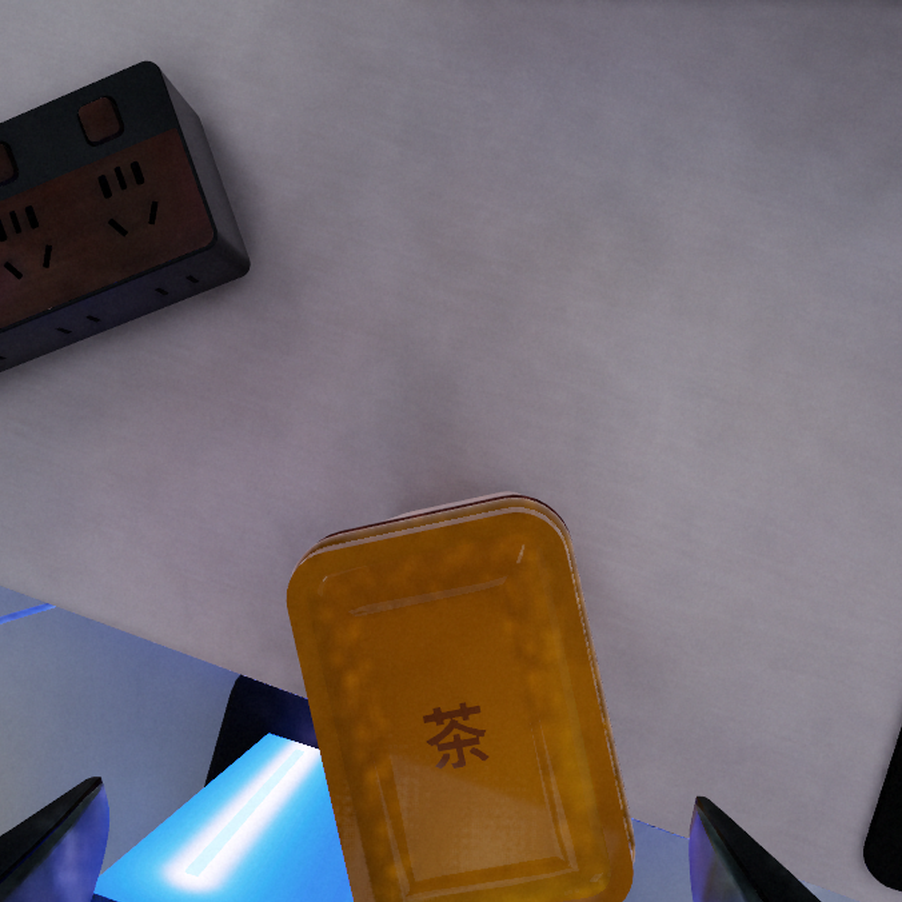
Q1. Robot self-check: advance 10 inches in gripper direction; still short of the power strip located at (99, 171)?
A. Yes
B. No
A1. B

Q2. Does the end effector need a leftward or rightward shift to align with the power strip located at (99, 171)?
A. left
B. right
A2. A

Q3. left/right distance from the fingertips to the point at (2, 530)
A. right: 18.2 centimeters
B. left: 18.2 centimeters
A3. B

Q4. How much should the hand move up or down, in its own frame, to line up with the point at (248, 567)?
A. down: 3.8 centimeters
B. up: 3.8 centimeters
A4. A

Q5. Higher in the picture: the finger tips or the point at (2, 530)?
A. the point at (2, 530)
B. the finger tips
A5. A

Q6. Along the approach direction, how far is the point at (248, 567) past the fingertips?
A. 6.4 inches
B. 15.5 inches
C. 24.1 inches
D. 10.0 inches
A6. A

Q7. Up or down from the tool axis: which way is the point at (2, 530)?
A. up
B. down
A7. B

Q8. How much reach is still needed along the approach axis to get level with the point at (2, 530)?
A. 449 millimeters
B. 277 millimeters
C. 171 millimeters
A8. C

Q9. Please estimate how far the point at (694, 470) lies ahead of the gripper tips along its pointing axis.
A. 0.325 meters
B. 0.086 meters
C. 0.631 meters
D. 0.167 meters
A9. D

